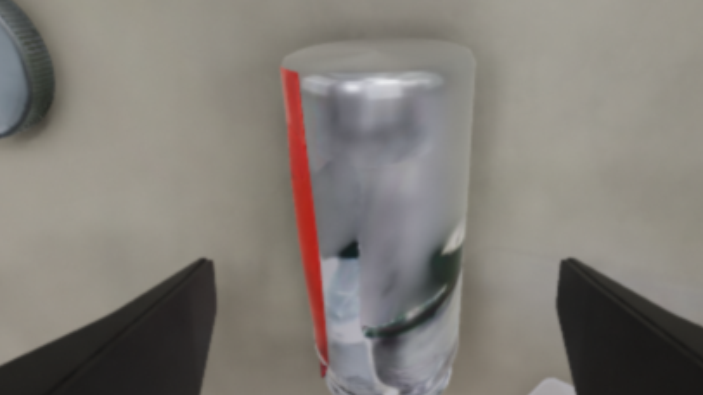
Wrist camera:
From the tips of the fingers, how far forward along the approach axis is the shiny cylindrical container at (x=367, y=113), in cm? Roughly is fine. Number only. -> 1
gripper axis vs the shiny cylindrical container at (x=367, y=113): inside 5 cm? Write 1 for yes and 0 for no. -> 1
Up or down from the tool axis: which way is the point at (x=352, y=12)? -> up
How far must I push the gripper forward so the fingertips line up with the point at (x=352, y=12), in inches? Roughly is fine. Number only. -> 2
